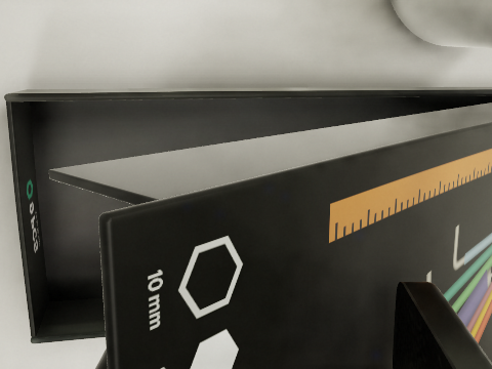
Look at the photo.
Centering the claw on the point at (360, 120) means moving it 4.0cm to the right and 2.1cm up.
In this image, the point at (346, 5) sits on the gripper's right.
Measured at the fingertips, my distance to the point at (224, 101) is 13.9cm.
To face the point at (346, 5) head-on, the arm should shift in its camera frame up.
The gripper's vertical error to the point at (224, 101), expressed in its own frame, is 3.1cm up.
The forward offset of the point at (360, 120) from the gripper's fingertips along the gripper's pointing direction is 14.7cm.
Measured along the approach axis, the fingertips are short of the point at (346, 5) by 14.9cm.
